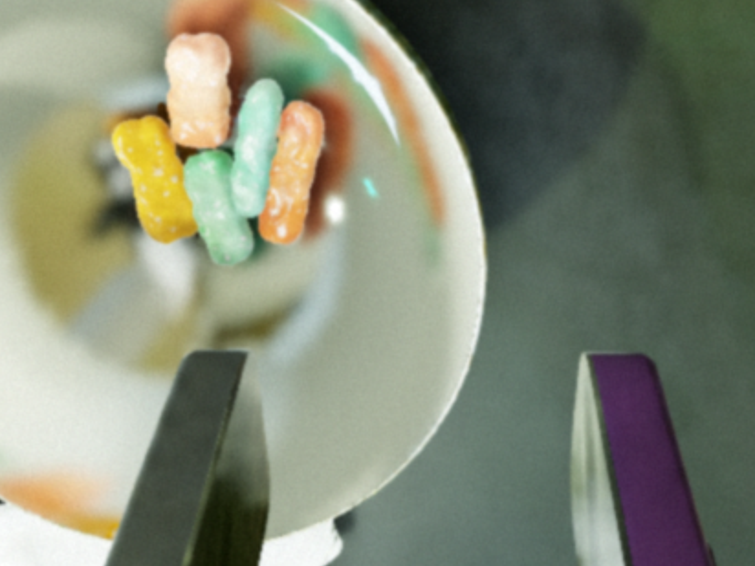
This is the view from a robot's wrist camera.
Seen from the camera, the gummy sweet at pixel x=198, y=110 lies at a depth of 207 millimetres.
Edge to edge, the gummy sweet at pixel x=198, y=110 spans 12 millimetres.
From the lens, the orange gummy sweet at pixel x=286, y=218 is about 212 millimetres away.
The estimated depth of the green gummy sweet at pixel x=250, y=178 from the camera is 211 millimetres.
